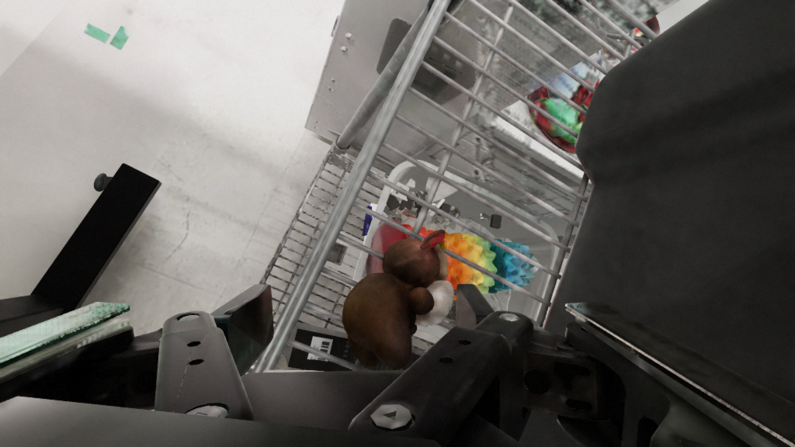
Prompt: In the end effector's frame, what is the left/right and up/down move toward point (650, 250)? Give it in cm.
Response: right 14.0 centimeters, up 1.4 centimeters

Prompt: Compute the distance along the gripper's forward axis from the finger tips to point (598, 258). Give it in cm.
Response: 7.1 centimeters

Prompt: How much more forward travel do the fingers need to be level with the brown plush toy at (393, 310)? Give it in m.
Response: 0.014 meters

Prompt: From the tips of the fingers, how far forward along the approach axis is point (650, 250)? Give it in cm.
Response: 4.2 centimeters

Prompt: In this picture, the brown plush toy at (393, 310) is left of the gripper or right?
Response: right

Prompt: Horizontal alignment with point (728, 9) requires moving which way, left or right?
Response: right

